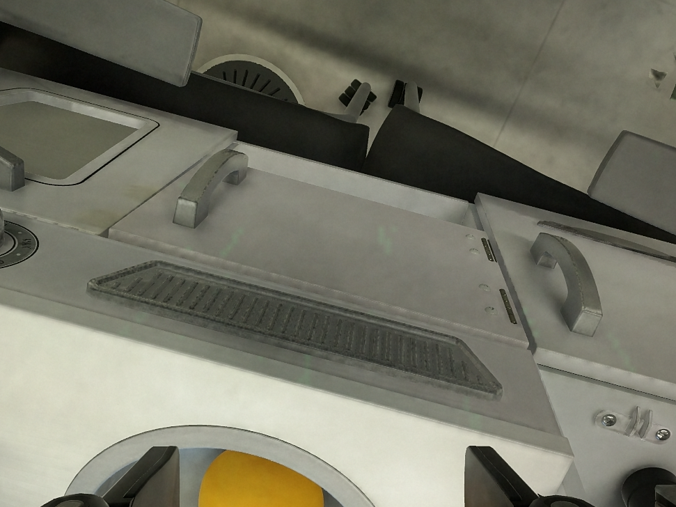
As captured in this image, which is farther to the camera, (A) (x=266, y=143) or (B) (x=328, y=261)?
(A) (x=266, y=143)

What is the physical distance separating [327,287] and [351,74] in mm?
787

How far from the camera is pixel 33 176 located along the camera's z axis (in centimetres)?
37.0

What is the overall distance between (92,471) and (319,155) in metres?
0.44

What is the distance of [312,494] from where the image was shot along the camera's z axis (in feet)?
0.96

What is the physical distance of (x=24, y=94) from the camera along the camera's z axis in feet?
1.75

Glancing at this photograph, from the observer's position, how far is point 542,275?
423 millimetres

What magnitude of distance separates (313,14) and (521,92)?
0.38 metres

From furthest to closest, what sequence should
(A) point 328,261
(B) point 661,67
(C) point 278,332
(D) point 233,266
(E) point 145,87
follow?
(B) point 661,67 → (E) point 145,87 → (A) point 328,261 → (D) point 233,266 → (C) point 278,332

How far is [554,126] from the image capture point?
1036 mm

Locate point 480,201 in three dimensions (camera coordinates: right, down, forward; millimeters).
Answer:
(135, -49, 564)

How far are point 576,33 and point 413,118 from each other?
1.683ft

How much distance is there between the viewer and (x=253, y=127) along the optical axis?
633mm

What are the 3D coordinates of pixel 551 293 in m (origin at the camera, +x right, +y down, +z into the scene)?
(0.143, 0.027, 0.397)

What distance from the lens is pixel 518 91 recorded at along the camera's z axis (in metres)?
1.02

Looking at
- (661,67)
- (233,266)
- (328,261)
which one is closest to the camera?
(233,266)

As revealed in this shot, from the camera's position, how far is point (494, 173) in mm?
626

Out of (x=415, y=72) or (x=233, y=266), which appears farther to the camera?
(x=415, y=72)

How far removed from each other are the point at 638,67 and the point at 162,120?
81.1cm

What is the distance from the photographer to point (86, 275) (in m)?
0.28

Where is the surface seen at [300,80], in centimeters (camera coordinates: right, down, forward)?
(-6.6, -30.6, 105.0)

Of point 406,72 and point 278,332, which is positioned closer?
point 278,332

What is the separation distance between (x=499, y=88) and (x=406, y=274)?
2.481ft
